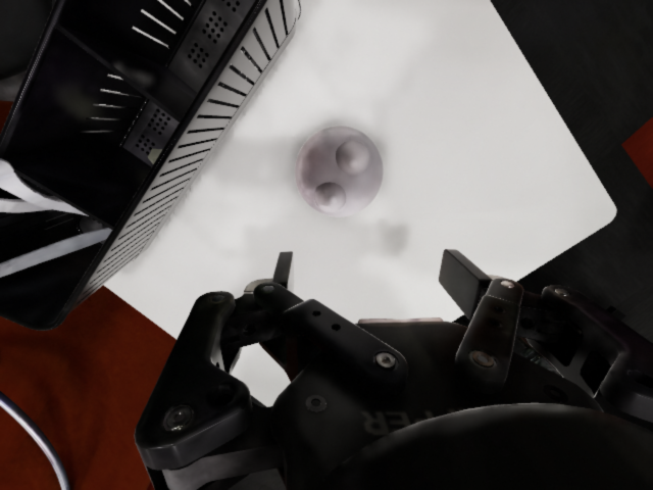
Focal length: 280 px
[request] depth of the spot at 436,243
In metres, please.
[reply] 0.287 metres
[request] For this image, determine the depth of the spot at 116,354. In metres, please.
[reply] 0.562 metres
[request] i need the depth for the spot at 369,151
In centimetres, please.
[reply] 22.1 centimetres
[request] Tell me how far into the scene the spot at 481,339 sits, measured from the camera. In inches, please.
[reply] 3.1 inches
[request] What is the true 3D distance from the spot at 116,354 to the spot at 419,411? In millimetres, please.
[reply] 693 millimetres
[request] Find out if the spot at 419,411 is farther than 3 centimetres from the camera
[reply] Yes
